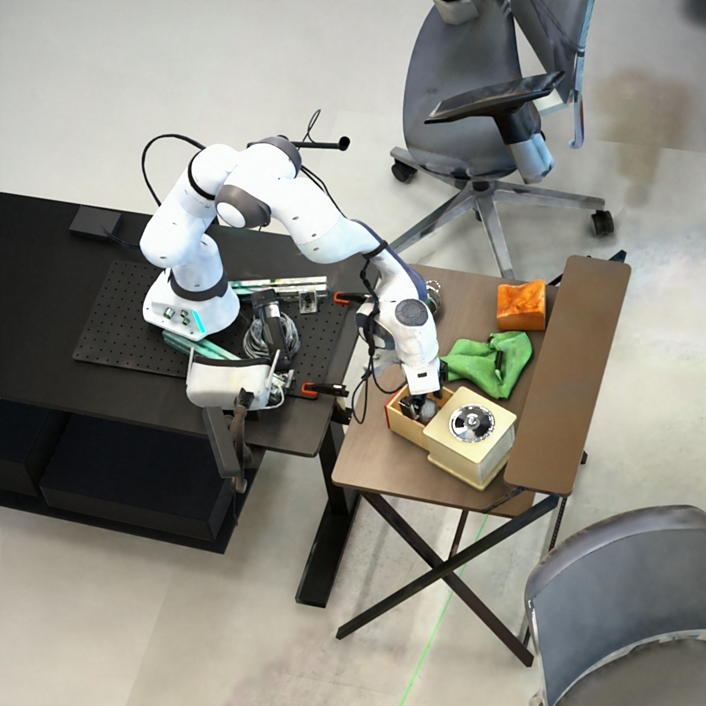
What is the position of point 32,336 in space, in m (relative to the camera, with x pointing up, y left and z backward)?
(0.038, 0.759, -4.750)

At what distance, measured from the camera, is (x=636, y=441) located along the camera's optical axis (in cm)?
523.5

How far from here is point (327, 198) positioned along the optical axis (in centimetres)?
408.1

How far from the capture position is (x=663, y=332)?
17.813 ft

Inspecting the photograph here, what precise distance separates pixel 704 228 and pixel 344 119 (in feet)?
3.76

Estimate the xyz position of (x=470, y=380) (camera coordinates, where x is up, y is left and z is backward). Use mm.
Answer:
(-63, -266, -4542)

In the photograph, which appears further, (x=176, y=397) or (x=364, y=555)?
(x=364, y=555)

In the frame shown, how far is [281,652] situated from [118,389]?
83.8cm

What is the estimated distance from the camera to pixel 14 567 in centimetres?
523.9

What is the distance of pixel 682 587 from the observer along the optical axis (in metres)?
4.15

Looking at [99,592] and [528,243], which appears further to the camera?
[528,243]

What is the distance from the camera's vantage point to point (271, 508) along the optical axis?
5.25 metres

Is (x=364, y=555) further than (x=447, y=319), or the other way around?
(x=364, y=555)

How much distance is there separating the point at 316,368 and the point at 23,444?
90.5cm

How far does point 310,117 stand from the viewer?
6053 millimetres

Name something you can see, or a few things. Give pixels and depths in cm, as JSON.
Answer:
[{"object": "grey office chair", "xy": [482, 119], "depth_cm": 524.5}, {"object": "green cloth", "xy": [507, 364], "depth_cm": 453.7}, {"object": "steel pot lid", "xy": [462, 421], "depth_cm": 434.1}, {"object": "orange block", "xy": [518, 305], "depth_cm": 456.8}]

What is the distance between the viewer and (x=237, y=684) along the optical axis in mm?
4959

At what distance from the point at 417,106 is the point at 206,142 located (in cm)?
95.3
